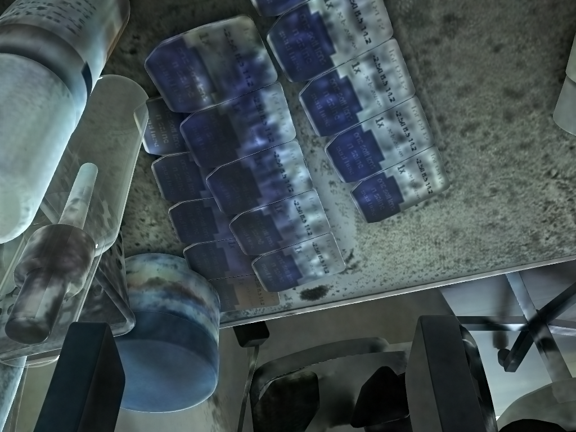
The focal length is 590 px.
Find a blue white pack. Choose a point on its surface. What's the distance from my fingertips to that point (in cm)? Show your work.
Where the fingertips would meet: pixel (266, 330), depth: about 12.6 cm
Blue white pack: pixel (346, 68), depth: about 23.6 cm
Ahead = object depth - fingertip depth = 23.6 - 12.6 = 11.0 cm
Right of the fingertips: about 2.8 cm
Down from the fingertips: about -8.4 cm
Straight-line distance = sqrt(ahead^2 + right^2 + down^2) = sqrt(11.0^2 + 2.8^2 + (-8.4)^2) = 14.1 cm
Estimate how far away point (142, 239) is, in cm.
32.0
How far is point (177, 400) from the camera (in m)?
0.322
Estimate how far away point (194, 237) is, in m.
0.309
